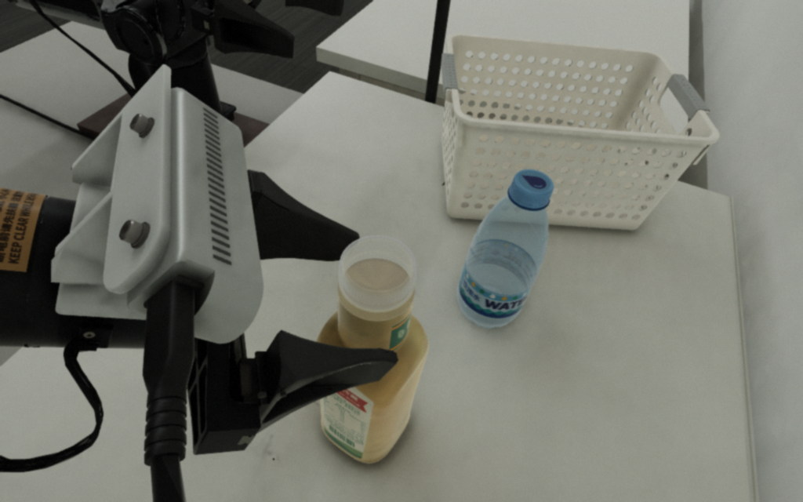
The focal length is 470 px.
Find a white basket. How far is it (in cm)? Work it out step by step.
Pixel: (562, 157)
Opposite edges: (443, 124), (714, 143)
Apparent size = √((714 - 443)² + (143 - 124)²) = 272 px
Real size ≈ 26.3 cm
Distance = focal length · real size / apparent size = 470 · 26.3 / 272 = 45.4 cm
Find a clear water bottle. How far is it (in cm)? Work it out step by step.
Pixel: (513, 271)
Opposite edges: (470, 246), (538, 272)
Apparent size = √((538 - 470)² + (272 - 246)²) = 73 px
Real size ≈ 6.2 cm
Distance = focal length · real size / apparent size = 470 · 6.2 / 73 = 39.9 cm
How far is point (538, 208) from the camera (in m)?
0.356
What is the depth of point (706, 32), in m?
1.077
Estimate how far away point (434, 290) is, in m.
0.483
